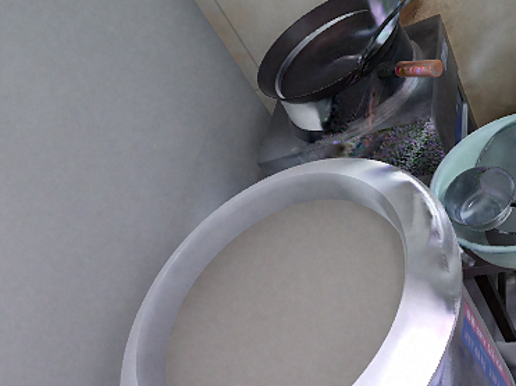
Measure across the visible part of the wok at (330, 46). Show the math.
True span ≈ 42.2 cm
Edges: (262, 92), (400, 1)
Span in pixels = √((400 − 262)² + (92 − 1)²) = 165 px
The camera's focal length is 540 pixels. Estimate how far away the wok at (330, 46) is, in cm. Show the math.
Distance from the camera = focal length × true span ÷ span in pixels = 540 × 42.2 ÷ 165 = 138.1 cm
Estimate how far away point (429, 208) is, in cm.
91.2
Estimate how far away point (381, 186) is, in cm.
97.1
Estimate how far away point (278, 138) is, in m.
1.571
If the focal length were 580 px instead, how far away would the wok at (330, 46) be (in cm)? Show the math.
Distance from the camera = focal length × true span ÷ span in pixels = 580 × 42.2 ÷ 165 = 148.3 cm
